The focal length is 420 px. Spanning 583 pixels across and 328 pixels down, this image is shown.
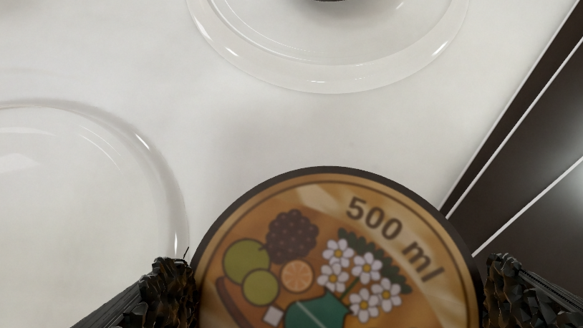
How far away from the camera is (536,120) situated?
0.188 metres

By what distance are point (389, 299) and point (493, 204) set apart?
0.349 ft

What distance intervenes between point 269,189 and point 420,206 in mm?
35

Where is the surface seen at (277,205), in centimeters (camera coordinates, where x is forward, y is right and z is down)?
(9.7, -0.3, 1.0)

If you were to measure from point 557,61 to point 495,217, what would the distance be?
0.091 meters

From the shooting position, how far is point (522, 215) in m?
0.170

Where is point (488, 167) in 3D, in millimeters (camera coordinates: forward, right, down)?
(180, 85, 1)

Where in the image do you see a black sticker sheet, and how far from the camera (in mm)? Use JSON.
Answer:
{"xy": [575, 28], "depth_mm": 210}

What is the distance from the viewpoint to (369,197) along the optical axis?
9.7 cm

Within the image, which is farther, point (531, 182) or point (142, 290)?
point (531, 182)

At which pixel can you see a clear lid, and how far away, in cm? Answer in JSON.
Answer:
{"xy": [255, 18], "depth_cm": 21.0}

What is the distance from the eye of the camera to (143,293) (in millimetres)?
66

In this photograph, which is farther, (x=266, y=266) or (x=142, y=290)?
(x=266, y=266)

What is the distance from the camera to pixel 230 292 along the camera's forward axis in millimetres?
91

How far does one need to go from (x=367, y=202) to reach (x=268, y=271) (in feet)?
0.089

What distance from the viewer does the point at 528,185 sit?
0.177m

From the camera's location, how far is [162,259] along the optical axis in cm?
7.5

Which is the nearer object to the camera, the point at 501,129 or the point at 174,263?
the point at 174,263

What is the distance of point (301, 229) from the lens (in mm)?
95
